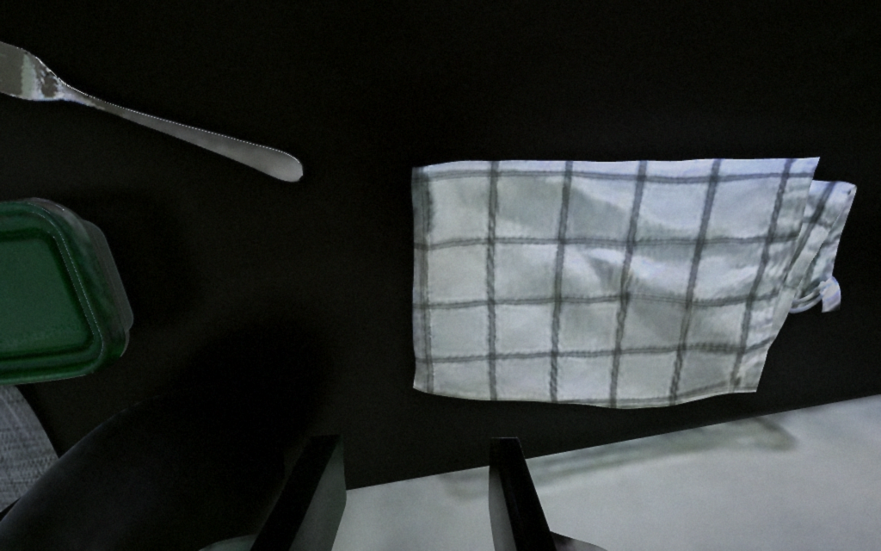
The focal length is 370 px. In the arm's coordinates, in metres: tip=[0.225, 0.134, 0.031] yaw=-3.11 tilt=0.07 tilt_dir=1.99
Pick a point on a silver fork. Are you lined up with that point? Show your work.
Silver fork: pixel (21, 79)
Going straight down, the gripper lands at: (423, 295)
Gap right in the image: about -0.189 m
Gap up in the image: about 0.109 m
Image right, in the arm's axes = (cos(yaw), sin(yaw)) = (cos(-3.11), sin(-3.11)) = (-1.000, -0.032)
Image up, in the arm's axes = (-sin(yaw), cos(yaw)) = (0.032, -1.000)
Move = gap right * image right + gap up * image up = -0.189 * (-1.000, -0.032) + 0.109 * (0.032, -1.000) = (0.192, -0.103) m
Target = tip + move = (0.225, 0.134) + (0.192, -0.103) = (0.417, 0.031) m
Distance to move = sqrt(0.192^2 + (-0.103)^2) = 0.218 m
Lined up (within 0.02 m)? 0.218 >= 0.02, so no
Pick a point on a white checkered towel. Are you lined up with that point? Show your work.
White checkered towel: pixel (505, 277)
Going straight down, the gripper lands at: (423, 295)
Gap right in the image: about 0.046 m
Gap up in the image: about 0.010 m
Image right, in the arm's axes = (cos(yaw), sin(yaw)) = (cos(-3.11), sin(-3.11)) = (-1.000, -0.032)
Image up, in the arm's axes = (-sin(yaw), cos(yaw)) = (0.032, -1.000)
Move = gap right * image right + gap up * image up = 0.046 * (-1.000, -0.032) + 0.010 * (0.032, -1.000) = (-0.046, -0.011) m
Target = tip + move = (0.225, 0.134) + (-0.046, -0.011) = (0.179, 0.123) m
Distance to move = sqrt((-0.046)^2 + (-0.011)^2) = 0.047 m
Lined up (within 0.02 m)? 0.047 >= 0.02, so no
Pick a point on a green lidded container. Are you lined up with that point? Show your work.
Green lidded container: pixel (103, 253)
Going straight down, the gripper lands at: (423, 295)
Gap right in the image: about -0.167 m
Gap up in the image: about 0.026 m
Image right, in the arm's axes = (cos(yaw), sin(yaw)) = (cos(-3.11), sin(-3.11)) = (-1.000, -0.032)
Image up, in the arm's axes = (-sin(yaw), cos(yaw)) = (0.032, -1.000)
Move = gap right * image right + gap up * image up = -0.167 * (-1.000, -0.032) + 0.026 * (0.032, -1.000) = (0.168, -0.021) m
Target = tip + move = (0.225, 0.134) + (0.168, -0.021) = (0.393, 0.113) m
Distance to move = sqrt(0.168^2 + (-0.021)^2) = 0.169 m
Lined up (within 0.02 m)? 0.169 >= 0.02, so no
